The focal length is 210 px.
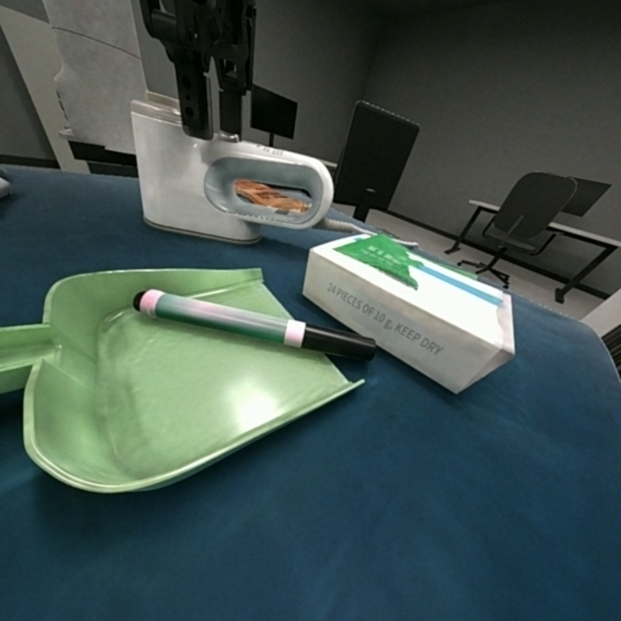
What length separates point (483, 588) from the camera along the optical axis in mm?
68

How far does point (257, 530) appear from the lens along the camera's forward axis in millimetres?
68

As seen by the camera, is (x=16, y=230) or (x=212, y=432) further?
(x=16, y=230)

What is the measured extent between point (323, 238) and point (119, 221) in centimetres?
23.5

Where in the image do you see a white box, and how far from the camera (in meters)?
[427,334], 0.125 meters

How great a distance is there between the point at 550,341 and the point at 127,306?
0.353 m

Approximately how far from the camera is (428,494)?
3.36 inches

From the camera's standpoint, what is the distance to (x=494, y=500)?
0.089m

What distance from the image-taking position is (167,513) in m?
0.067

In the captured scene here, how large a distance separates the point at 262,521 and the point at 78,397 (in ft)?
0.251

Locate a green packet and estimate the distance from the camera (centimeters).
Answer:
(381, 247), 18.7 centimeters

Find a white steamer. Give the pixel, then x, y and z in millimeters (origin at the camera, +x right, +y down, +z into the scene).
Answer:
(204, 200), at (-104, -107, 206)

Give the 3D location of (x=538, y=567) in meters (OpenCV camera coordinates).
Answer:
(0.080, 0.090, 0.074)

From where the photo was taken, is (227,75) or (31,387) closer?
(31,387)

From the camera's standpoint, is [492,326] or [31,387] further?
[492,326]

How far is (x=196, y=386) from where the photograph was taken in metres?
0.097

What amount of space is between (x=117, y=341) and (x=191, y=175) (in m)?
0.169

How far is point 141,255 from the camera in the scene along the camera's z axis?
176mm

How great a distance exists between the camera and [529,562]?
0.075 meters

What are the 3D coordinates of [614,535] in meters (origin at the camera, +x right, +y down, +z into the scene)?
(0.119, 0.088, 0.083)
